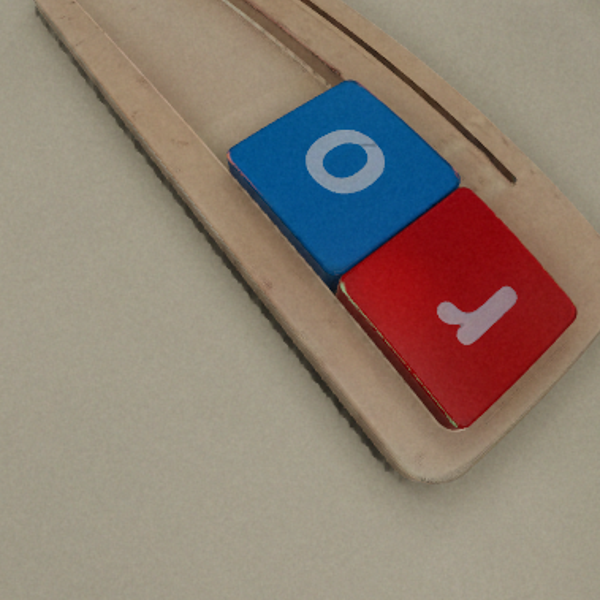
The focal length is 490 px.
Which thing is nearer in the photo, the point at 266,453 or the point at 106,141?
the point at 266,453

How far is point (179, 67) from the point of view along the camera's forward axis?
107 millimetres

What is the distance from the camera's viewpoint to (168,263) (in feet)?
0.31

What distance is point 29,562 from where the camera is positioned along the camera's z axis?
7.5 cm

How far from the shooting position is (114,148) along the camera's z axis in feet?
0.34

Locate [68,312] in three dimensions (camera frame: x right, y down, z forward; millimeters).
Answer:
(-46, 3, 90)

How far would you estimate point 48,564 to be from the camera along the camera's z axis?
0.07 metres

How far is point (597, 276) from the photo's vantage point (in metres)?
0.09

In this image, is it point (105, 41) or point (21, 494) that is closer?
point (21, 494)

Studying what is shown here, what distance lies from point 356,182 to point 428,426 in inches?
1.73

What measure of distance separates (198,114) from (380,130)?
41 millimetres

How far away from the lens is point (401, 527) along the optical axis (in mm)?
78

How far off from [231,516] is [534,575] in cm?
5.8

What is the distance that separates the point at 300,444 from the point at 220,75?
8.4 centimetres

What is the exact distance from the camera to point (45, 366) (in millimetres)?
87

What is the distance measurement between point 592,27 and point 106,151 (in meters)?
0.15

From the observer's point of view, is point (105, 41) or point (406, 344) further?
point (105, 41)

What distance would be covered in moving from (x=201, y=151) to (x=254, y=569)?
0.261 ft

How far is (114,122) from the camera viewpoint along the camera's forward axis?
10.5 cm

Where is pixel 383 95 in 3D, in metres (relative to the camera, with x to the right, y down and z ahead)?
(0.018, -0.044, 0.097)

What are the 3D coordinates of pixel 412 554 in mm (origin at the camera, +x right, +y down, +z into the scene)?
(20, 45, 77)
